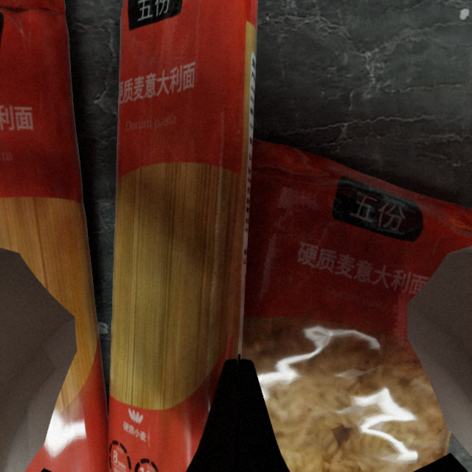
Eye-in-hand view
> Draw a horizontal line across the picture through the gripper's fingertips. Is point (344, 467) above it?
no
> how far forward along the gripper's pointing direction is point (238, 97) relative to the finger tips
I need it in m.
0.084
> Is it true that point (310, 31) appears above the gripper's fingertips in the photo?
yes
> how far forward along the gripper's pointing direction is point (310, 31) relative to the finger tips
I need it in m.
0.175
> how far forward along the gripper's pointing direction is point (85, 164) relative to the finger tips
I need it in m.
0.113
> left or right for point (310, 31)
right
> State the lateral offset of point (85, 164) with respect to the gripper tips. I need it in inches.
left by 3.2
